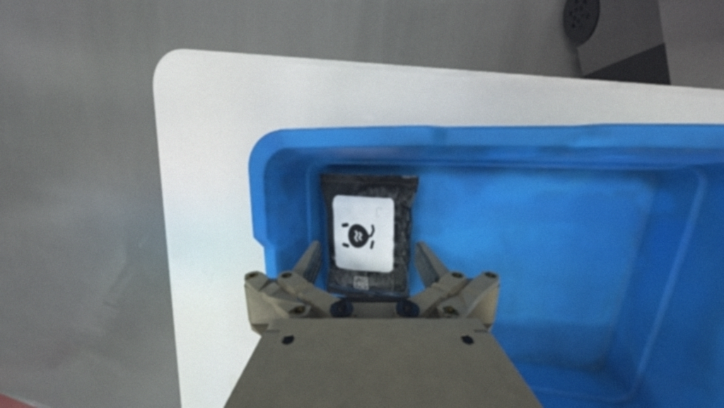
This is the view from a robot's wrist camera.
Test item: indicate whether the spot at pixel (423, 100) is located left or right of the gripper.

Relative to my fingers, the spot at pixel (423, 100) is on my right.

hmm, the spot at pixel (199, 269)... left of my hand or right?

In this image, the spot at pixel (199, 269) sits on the gripper's left.

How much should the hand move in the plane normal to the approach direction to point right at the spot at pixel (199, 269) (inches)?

Aligning the claw with the spot at pixel (199, 269) in gripper coordinates takes 7.9 inches to the left and 2.3 inches down.

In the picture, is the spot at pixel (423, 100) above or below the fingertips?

In the picture, the spot at pixel (423, 100) is above the fingertips.

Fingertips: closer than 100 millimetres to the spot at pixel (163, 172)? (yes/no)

No

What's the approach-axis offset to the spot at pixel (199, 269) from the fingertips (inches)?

Depth-wise, along the approach, the spot at pixel (199, 269) lies in front of the fingers by 2.7 inches.

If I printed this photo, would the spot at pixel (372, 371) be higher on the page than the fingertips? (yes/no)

No.

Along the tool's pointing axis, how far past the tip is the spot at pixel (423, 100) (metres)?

Counting only the direction the gripper points, the spot at pixel (423, 100) is ahead of the jaw tips by 0.025 metres.

